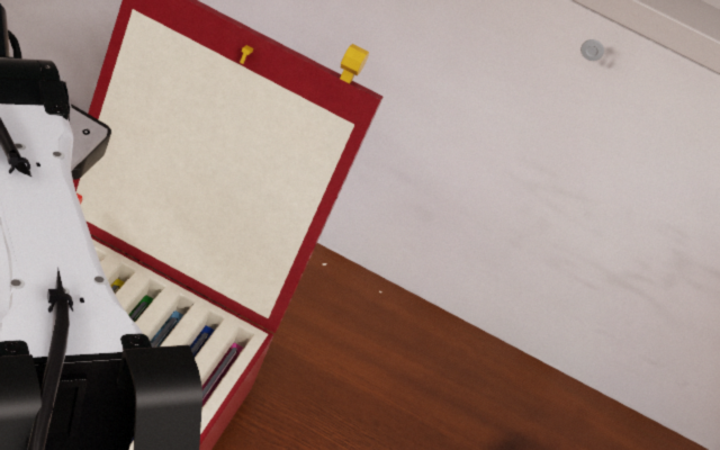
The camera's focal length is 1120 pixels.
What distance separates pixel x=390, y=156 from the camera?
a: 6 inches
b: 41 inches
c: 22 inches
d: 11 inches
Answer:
b
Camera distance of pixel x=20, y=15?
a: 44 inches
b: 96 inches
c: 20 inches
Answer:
a
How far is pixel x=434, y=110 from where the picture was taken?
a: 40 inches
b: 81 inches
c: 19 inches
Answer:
a
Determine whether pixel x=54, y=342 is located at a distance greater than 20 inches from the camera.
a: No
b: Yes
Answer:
a
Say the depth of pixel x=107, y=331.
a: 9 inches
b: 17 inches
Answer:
b
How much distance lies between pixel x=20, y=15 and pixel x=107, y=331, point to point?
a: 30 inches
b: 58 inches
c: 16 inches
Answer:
a
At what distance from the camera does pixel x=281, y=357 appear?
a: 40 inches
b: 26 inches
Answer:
a
